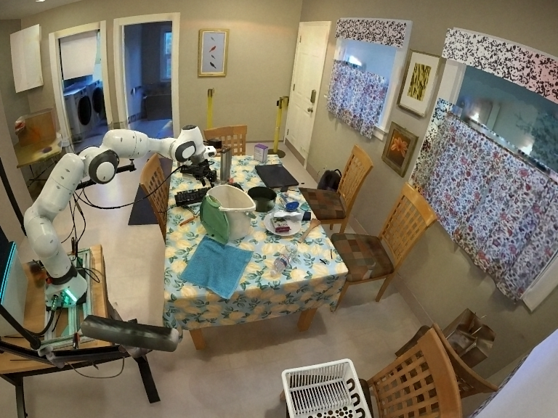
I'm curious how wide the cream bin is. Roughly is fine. Something like 1 foot.
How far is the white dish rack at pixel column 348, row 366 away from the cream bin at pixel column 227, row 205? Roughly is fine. My estimate is 4 feet.
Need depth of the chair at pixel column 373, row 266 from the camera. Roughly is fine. Its depth is about 6 feet.
